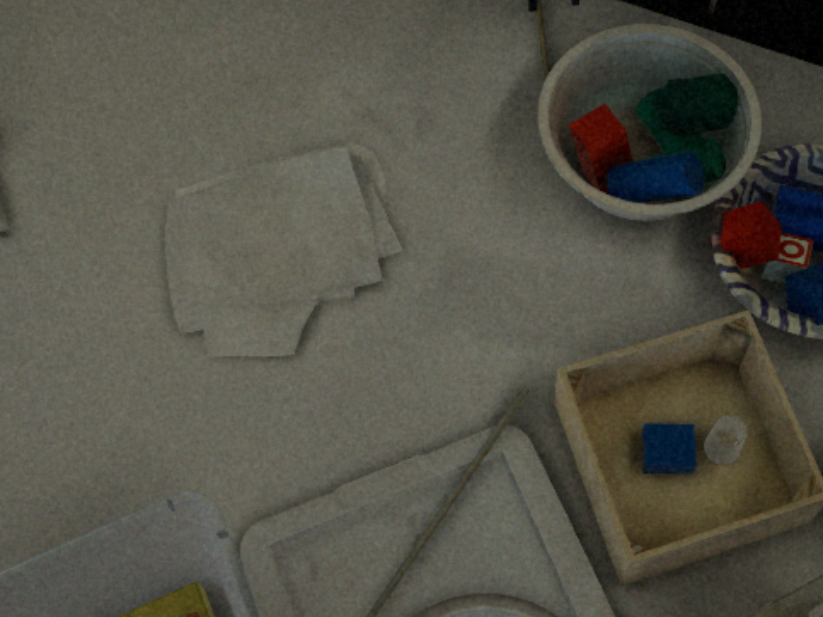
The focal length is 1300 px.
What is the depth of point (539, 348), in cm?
89.2
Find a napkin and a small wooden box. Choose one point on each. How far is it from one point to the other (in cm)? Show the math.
Napkin: at (299, 253), depth ≈ 91.7 cm
Small wooden box: at (699, 375), depth ≈ 87.9 cm
Gap in the image plane ≈ 28.9 cm
Depth gap = 91.7 - 87.9 = 3.8 cm
Straight-line distance = sqrt(gap in the image plane^2 + depth gap^2) = sqrt(28.9^2 + 3.8^2) = 29.1 cm
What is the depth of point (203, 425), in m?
0.870
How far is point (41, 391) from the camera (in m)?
0.881
